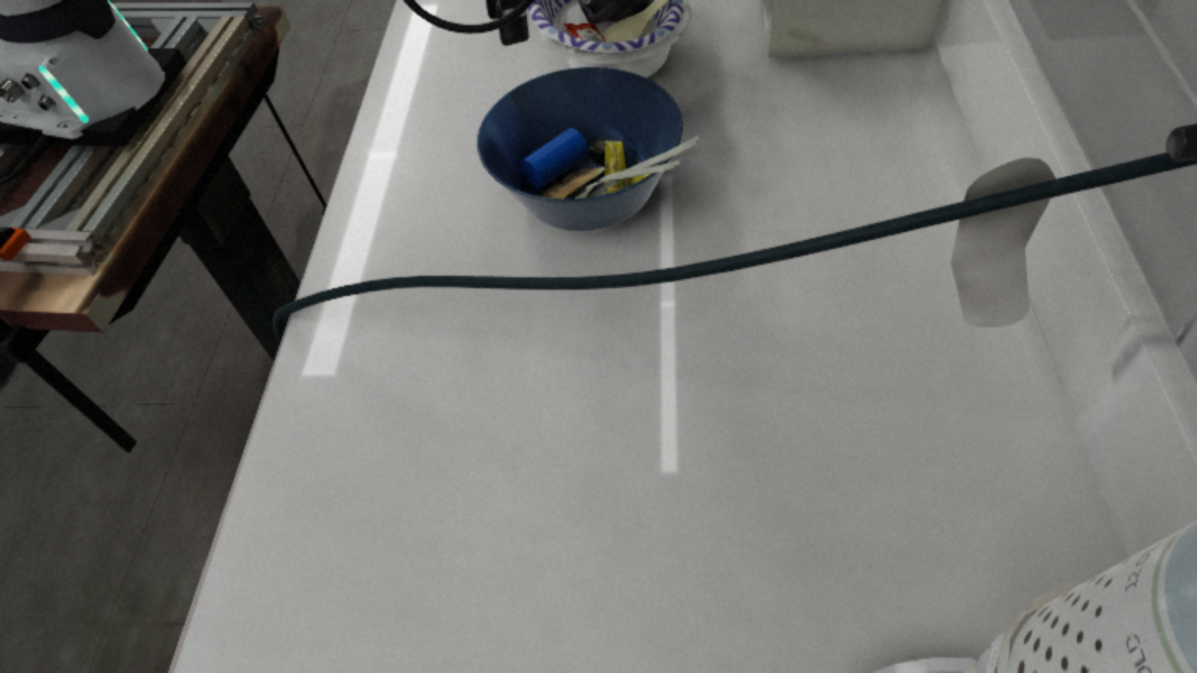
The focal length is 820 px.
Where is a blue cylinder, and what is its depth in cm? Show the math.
Pixel: (538, 167)
Endpoints: (525, 178), (584, 137)
Size in pixels = sqrt((584 - 525)**2 + (178 - 137)**2) = 72 px
Actual size ~ 6.6 cm
Distance = focal length * actual size / size in pixels = 820 * 6.6 / 72 = 75.2 cm
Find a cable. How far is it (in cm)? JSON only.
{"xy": [1119, 175], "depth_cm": 37.9}
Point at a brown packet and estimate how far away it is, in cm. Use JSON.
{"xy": [560, 187], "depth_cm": 73.1}
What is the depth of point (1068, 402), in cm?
56.6
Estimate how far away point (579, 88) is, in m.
0.754
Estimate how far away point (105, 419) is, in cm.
108.6
